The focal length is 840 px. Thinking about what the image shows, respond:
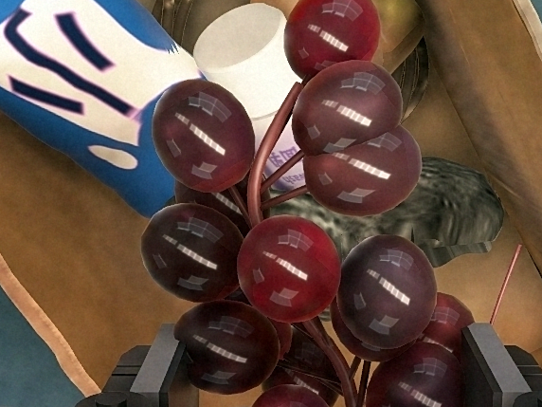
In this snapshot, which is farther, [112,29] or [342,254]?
[342,254]

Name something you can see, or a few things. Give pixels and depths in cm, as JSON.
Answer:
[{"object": "red grapes", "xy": [399, 321], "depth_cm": 15.3}]

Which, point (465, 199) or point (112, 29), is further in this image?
point (465, 199)

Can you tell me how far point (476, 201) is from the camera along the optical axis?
306mm

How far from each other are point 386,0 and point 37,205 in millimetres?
123

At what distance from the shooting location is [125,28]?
231mm

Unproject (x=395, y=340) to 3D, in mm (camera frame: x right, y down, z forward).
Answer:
(23, 25, 156)

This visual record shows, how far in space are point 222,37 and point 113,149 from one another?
50mm

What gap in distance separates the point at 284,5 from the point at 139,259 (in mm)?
97

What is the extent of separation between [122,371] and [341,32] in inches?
3.03

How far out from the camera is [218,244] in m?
0.159

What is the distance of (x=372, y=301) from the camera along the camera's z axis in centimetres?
15.2

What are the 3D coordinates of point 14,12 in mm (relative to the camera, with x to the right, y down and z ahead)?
(-63, -47, 211)

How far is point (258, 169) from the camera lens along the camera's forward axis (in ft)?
0.520

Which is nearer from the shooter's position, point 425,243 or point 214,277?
point 214,277

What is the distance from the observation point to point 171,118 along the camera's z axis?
0.505 feet

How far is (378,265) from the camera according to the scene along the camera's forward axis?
0.500ft

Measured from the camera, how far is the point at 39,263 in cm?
21.9
